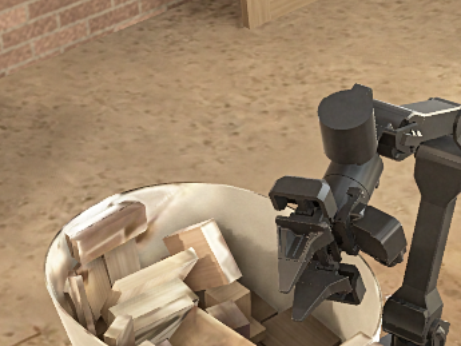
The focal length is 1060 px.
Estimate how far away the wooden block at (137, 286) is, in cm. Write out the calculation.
Physical span ≈ 14.0 cm
Opposite edges: (103, 305), (196, 256)
Span in pixels = √((196 - 103)² + (305 - 256)²) = 105 px
Depth = focal length · physical span / span in pixels = 1060 · 14.0 / 105 = 141.3 cm
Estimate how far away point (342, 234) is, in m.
1.120
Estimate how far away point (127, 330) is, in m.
1.242
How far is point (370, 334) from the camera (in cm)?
130.4
